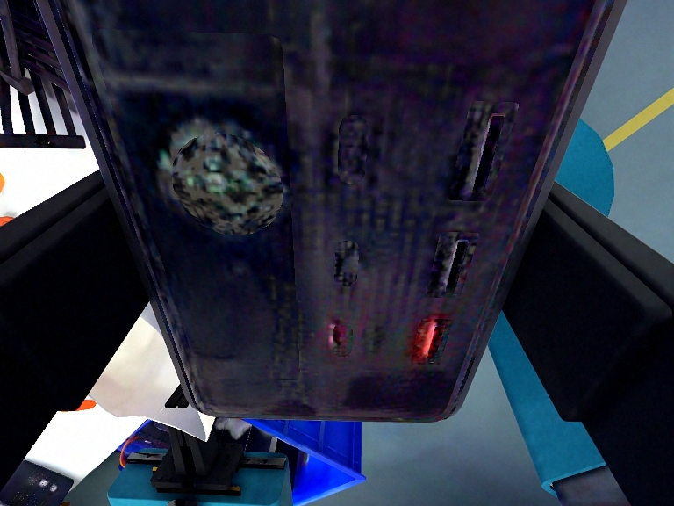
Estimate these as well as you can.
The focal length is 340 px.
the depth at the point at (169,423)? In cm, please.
24 cm
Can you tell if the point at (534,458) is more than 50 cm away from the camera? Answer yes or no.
no
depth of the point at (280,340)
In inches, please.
3 in
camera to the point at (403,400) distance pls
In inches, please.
3 in
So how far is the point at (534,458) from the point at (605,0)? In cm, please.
47 cm
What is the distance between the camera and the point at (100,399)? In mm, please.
228 mm
